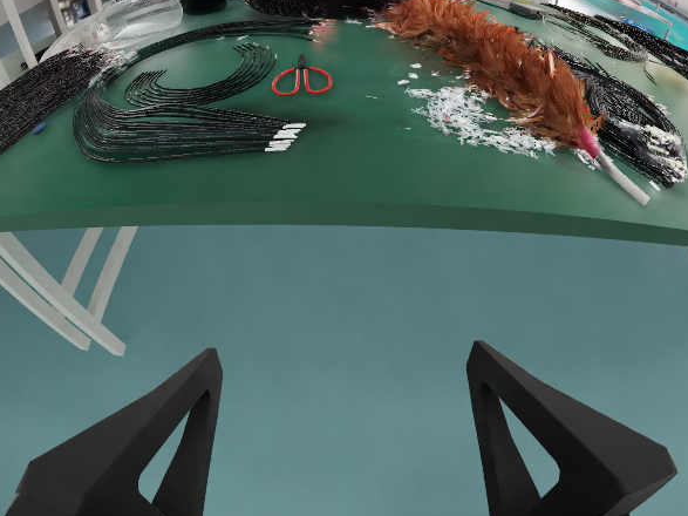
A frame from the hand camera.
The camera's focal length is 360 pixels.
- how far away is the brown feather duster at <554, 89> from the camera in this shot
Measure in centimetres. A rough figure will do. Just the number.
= 33
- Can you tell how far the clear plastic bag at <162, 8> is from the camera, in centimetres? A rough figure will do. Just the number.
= 69
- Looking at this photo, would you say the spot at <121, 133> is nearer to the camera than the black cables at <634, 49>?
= Yes
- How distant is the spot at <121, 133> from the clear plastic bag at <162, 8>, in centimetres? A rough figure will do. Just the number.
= 64
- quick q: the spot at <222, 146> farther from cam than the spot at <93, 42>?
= No
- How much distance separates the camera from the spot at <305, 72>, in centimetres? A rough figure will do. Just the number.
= 44
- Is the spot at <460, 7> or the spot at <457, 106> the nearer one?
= spot at <457, 106>
